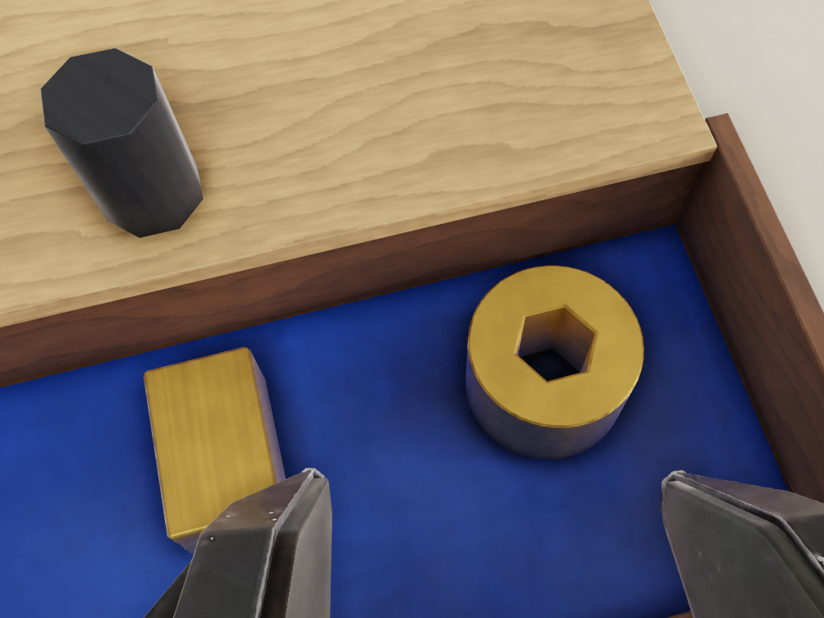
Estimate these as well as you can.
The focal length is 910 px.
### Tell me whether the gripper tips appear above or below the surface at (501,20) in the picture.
Below.

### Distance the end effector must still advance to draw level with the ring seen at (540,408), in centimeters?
2.3

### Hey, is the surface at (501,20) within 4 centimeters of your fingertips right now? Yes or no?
No.

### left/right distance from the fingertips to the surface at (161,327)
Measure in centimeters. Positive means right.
-4.9

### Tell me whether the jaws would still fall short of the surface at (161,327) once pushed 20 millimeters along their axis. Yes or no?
Yes.

